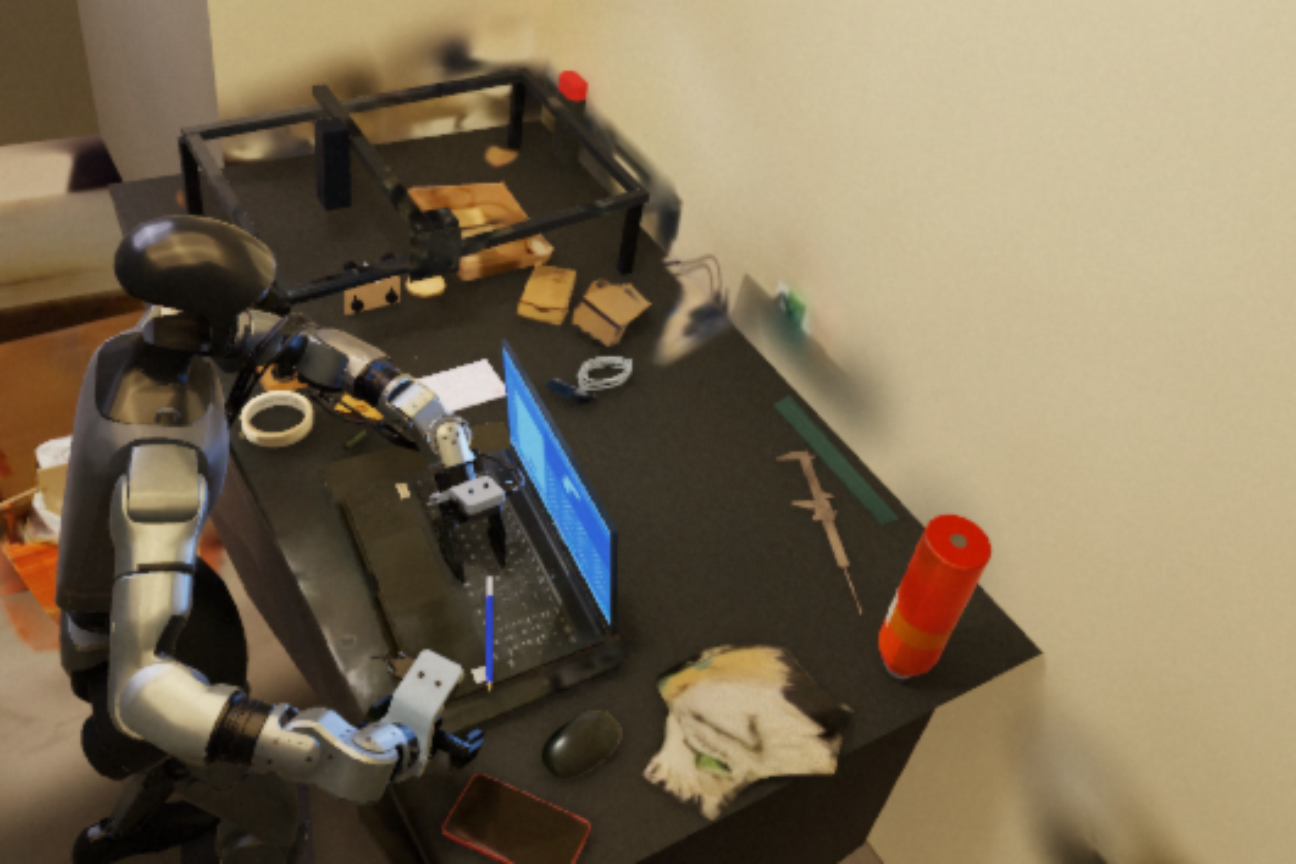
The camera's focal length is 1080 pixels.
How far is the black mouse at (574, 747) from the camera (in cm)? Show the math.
Real span ≈ 9.5 cm
Edge pixels: (544, 768), (614, 721)
Span in the image = √((614 - 544)² + (768 - 721)²) = 84 px
Depth = focal length · real span / span in the image = 1080 · 9.5 / 84 = 122.1 cm
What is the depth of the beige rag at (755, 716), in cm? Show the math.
Real span ≈ 23.9 cm
Edge pixels: (652, 757), (823, 690)
Span in the image = √((823 - 652)² + (757 - 690)²) = 184 px
Depth = focal length · real span / span in the image = 1080 · 23.9 / 184 = 140.3 cm
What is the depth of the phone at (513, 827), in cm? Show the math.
Real span ≈ 14.9 cm
Edge pixels: (456, 801), (578, 857)
Span in the image = √((578 - 456)² + (857 - 801)²) = 134 px
Depth = focal length · real span / span in the image = 1080 · 14.9 / 134 = 120.1 cm
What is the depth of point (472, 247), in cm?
171.5
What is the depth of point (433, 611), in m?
1.353
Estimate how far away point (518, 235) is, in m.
1.771
